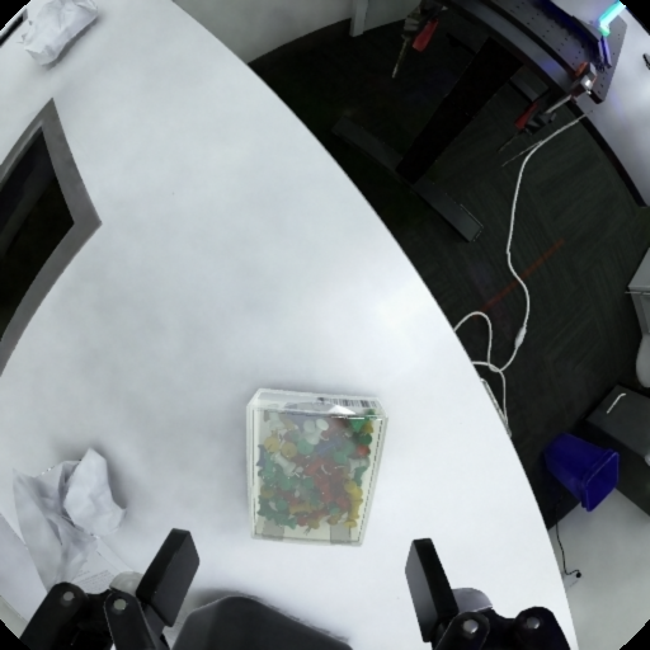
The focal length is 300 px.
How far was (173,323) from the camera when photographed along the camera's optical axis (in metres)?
0.155

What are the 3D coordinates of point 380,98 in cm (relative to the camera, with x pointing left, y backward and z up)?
(-21.2, -92.1, 87.1)

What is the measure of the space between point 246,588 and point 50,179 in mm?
595

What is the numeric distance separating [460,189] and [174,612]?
1223mm

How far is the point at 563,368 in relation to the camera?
1.062 m

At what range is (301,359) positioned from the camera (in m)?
0.158

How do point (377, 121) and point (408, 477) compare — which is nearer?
point (408, 477)

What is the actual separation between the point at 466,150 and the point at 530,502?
119.1 centimetres

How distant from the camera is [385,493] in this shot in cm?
17.0

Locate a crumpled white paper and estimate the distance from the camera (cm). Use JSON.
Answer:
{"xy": [61, 537], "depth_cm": 11.2}

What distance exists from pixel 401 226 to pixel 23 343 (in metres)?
1.037

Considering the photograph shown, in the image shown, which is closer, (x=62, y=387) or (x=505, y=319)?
(x=62, y=387)

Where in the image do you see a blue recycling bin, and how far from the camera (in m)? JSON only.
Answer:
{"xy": [585, 469], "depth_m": 0.785}

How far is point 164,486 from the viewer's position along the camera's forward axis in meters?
0.169

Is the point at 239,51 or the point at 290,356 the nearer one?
the point at 290,356

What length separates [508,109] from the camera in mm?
918

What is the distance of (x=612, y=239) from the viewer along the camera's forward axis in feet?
3.240

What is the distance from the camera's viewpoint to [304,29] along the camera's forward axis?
29.44 inches

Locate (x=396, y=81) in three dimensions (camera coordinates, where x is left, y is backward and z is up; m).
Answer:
(-0.286, -0.909, 0.970)
